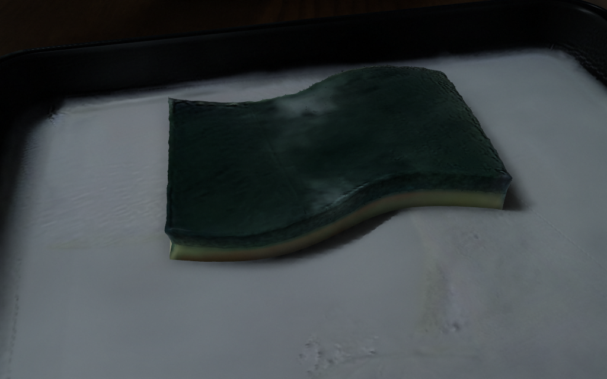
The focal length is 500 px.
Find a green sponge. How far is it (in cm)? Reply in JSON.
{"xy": [258, 209], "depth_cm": 15.2}
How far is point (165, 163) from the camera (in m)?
0.187
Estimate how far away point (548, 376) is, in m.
0.133
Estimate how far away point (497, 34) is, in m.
0.235
